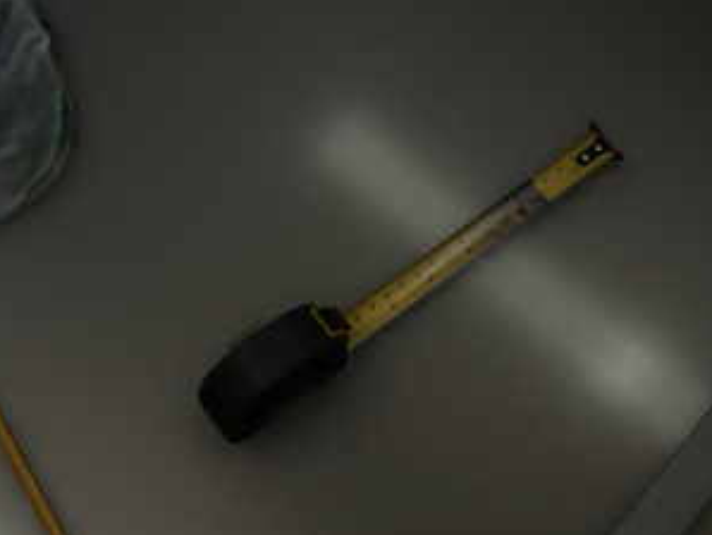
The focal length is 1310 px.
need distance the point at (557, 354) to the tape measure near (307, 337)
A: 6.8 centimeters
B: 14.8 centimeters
B: 14.8 centimeters
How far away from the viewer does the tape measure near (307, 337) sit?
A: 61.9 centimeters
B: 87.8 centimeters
A: 61.9 centimeters
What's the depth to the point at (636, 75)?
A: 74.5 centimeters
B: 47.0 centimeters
A: 74.5 centimeters
